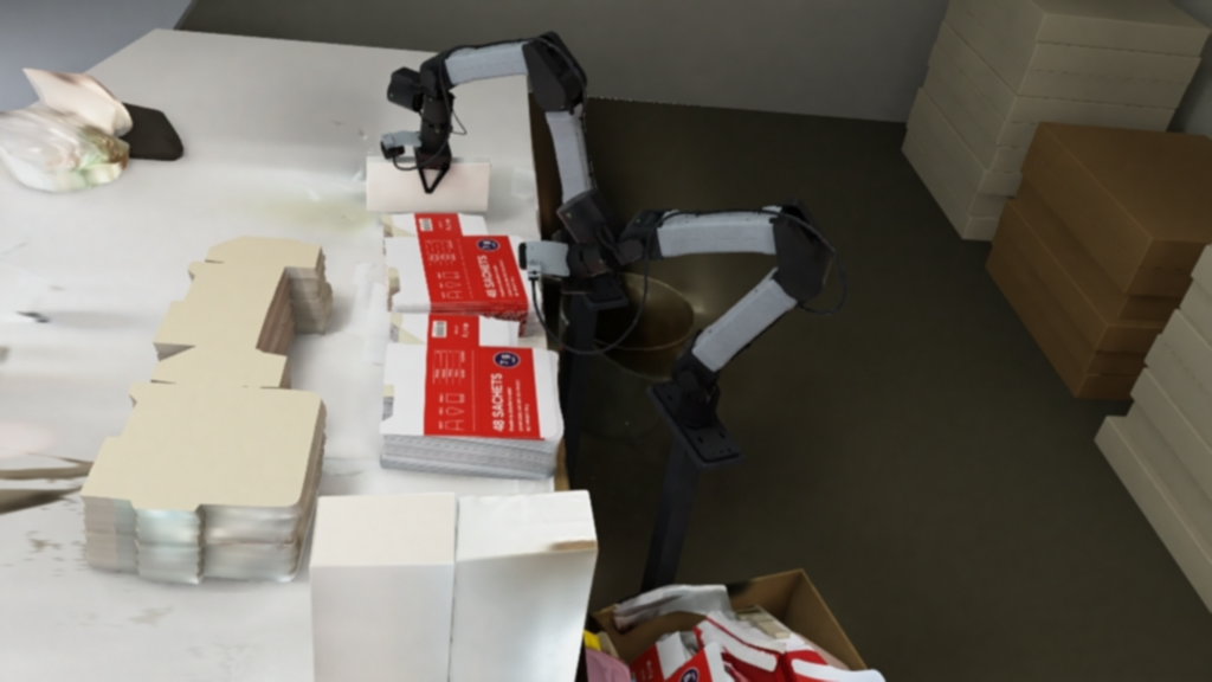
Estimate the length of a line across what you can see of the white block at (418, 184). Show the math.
Physical span ~ 24.2 cm
Endpoints: (366, 184), (488, 184)
Apparent span = 488 - 366 = 122 px
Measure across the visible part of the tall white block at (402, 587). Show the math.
Physical span ~ 15.0 cm
Endpoints: (310, 587), (454, 587)
Apparent span = 454 - 310 = 144 px
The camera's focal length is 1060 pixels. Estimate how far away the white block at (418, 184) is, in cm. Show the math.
Distance from the camera = focal length * physical span / apparent span = 1060 * 24.2 / 122 = 210.3 cm
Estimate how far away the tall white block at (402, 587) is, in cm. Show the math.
Distance from the camera = focal length * physical span / apparent span = 1060 * 15.0 / 144 = 110.4 cm
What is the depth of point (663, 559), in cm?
192.8
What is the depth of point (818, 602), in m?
1.909
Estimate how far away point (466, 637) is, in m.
1.191
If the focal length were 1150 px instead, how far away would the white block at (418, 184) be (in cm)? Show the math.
Distance from the camera = focal length * physical span / apparent span = 1150 * 24.2 / 122 = 228.1 cm
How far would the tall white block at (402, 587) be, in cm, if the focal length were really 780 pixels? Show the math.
Distance from the camera = focal length * physical span / apparent span = 780 * 15.0 / 144 = 81.2 cm
